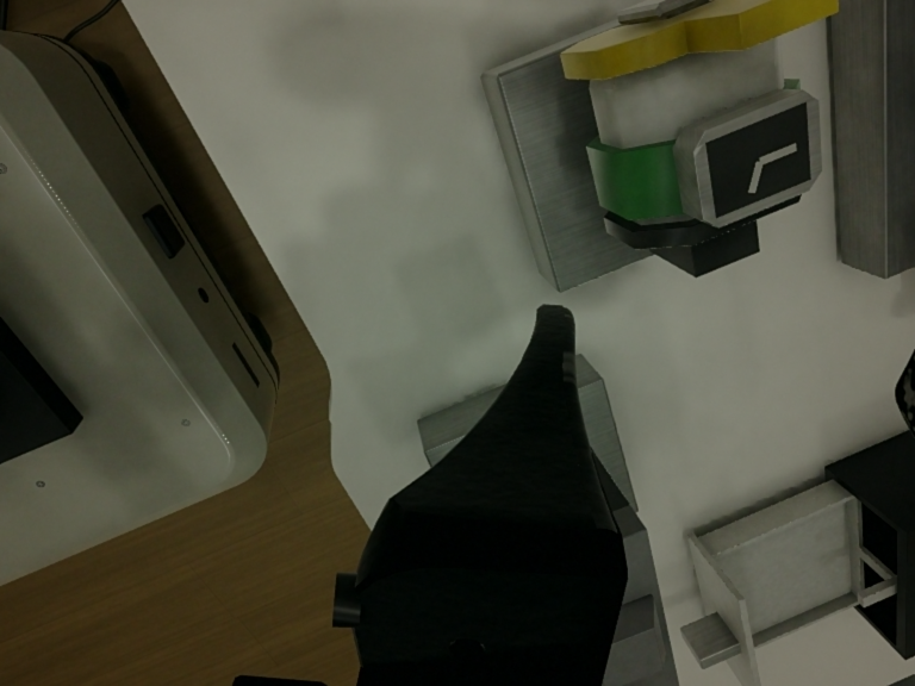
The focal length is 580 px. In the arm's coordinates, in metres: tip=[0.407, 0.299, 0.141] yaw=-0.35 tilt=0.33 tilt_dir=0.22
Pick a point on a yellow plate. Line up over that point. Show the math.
Yellow plate: pixel (708, 36)
Where the gripper would land: (550, 221)
Gap right in the image ≈ 0.009 m
Gap up in the image ≈ 0.058 m
Image right, in the arm's axes = (cos(yaw), sin(yaw)) = (cos(-0.35), sin(-0.35)) = (0.939, -0.343)
Image up, in the arm's axes = (-sin(yaw), cos(yaw)) = (0.343, 0.939)
Move = gap right × image right + gap up × image up = 0.009 × (0.939, -0.343) + 0.058 × (0.343, 0.939) = (0.028, 0.051) m
Target = tip + move = (0.407, 0.299) + (0.028, 0.051) = (0.435, 0.350) m
Distance to move = √(0.028² + 0.051²) = 0.058 m
Lined up before the move (within 0.02 m)? 0.058 ≥ 0.02, so no
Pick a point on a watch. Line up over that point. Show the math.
Watch: pixel (749, 137)
Where the gripper would land: (550, 221)
Gap right in the image ≈ 0.025 m
Gap up in the image ≈ 0.036 m
Image right, in the arm's axes = (cos(yaw), sin(yaw)) = (cos(-0.35), sin(-0.35)) = (0.939, -0.343)
Image up, in the arm's axes = (-sin(yaw), cos(yaw)) = (0.343, 0.939)
Move = gap right × image right + gap up × image up = 0.025 × (0.939, -0.343) + 0.036 × (0.343, 0.939) = (0.036, 0.025) m
Target = tip + move = (0.407, 0.299) + (0.036, 0.025) = (0.443, 0.324) m
Distance to move = √(0.036² + 0.025²) = 0.044 m
Lined up before the move (within 0.02 m)? 0.044 ≥ 0.02, so no
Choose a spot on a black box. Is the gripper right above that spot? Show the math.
Black box: pixel (839, 523)
Where the gripper would land: (550, 221)
Gap right in the image ≈ 0.195 m
Gap up in the image ≈ -0.190 m
Image right, in the arm's axes = (cos(yaw), sin(yaw)) = (cos(-0.35), sin(-0.35)) = (0.939, -0.343)
Image up, in the arm's axes = (-sin(yaw), cos(yaw)) = (0.343, 0.939)
Move = gap right × image right + gap up × image up = 0.195 × (0.939, -0.343) + (-0.190) × (0.343, 0.939) = (0.118, -0.245) m
Target = tip + move = (0.407, 0.299) + (0.118, -0.245) = (0.525, 0.054) m
Distance to move = √(0.118² + (-0.245)²) = 0.272 m
Lined up (within 0.02 m)? 0.272 ≥ 0.02, so no
